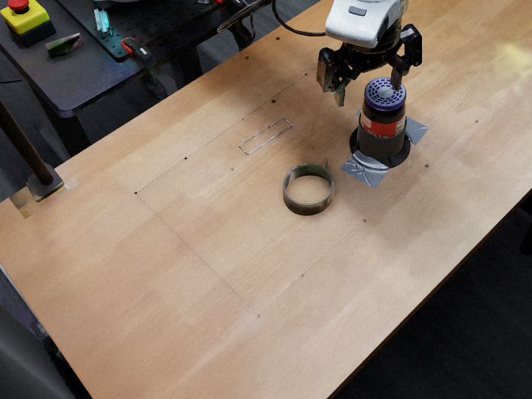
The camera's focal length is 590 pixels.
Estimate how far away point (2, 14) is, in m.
1.219
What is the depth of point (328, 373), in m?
0.795
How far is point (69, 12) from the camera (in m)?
1.297
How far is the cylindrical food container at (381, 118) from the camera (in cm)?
94.7
